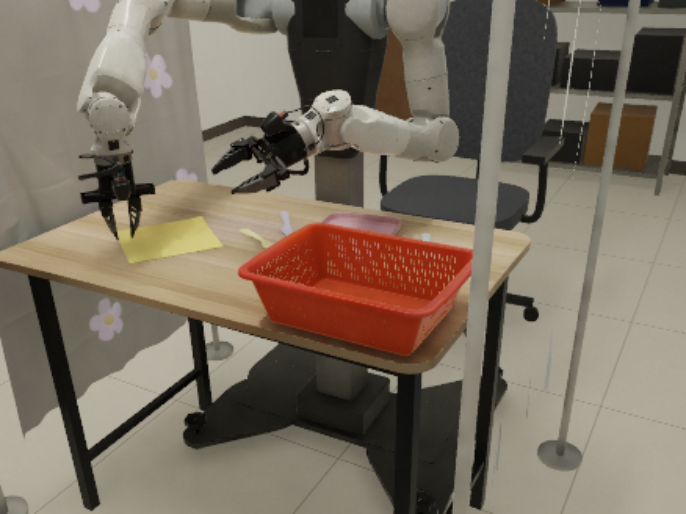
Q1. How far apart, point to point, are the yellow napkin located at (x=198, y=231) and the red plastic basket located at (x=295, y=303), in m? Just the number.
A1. 0.53

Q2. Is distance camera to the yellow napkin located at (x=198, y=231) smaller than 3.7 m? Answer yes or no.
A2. Yes.

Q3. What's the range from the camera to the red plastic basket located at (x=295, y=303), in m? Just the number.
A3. 1.12

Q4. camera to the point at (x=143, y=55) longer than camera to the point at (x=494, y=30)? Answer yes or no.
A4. Yes.

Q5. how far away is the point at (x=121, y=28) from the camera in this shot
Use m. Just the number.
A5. 1.40

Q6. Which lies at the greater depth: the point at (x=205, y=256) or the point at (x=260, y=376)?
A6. point at (x=260, y=376)

